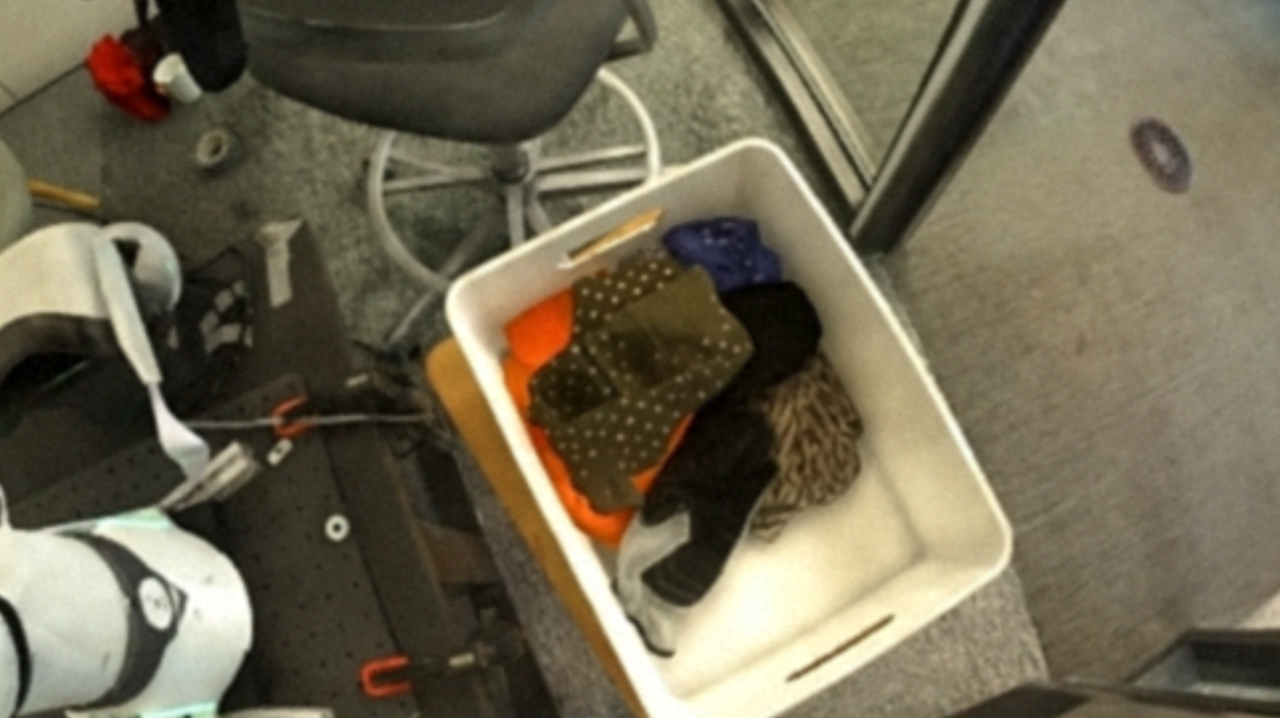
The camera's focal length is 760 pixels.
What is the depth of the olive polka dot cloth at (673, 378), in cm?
58.9
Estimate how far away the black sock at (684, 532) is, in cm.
63.2
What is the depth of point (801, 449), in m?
0.617
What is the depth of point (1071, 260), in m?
1.345
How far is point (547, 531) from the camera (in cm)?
67.1
